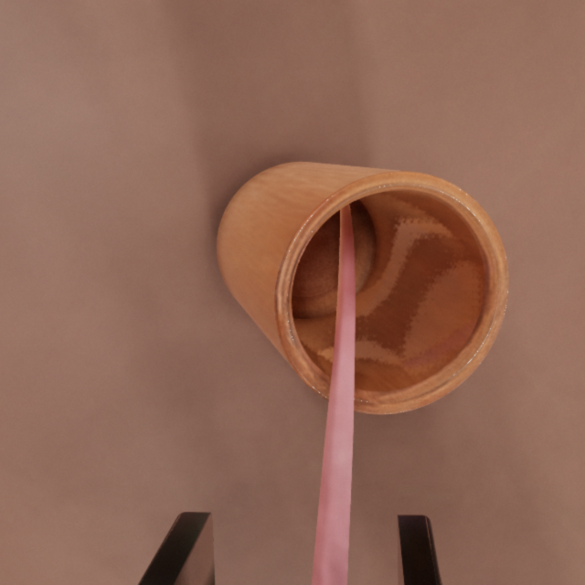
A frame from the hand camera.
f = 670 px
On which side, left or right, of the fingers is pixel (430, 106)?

right

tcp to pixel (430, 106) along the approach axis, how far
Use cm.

about 20.6 centimetres

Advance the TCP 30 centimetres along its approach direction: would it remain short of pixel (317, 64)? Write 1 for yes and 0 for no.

0

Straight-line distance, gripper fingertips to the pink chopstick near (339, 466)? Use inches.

about 1.2 inches

